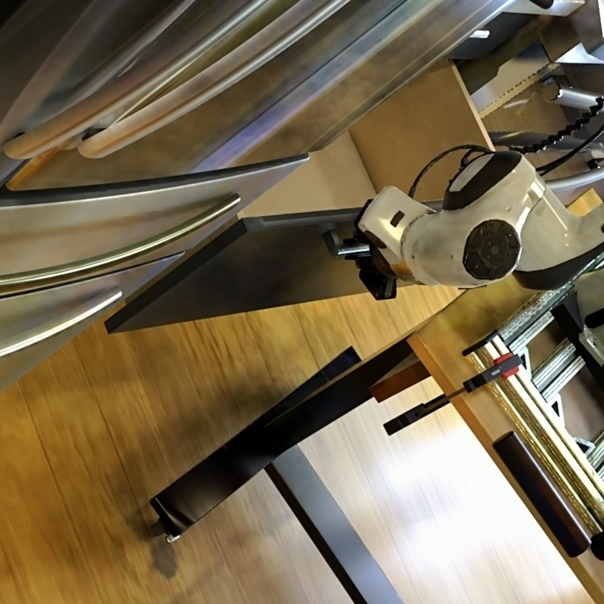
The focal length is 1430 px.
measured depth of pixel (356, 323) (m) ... 2.91
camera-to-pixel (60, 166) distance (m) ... 1.26
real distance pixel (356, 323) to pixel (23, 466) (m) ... 0.90
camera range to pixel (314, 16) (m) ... 1.04
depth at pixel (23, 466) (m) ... 2.23
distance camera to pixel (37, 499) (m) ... 2.22
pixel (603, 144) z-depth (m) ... 2.85
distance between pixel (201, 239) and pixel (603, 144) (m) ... 1.35
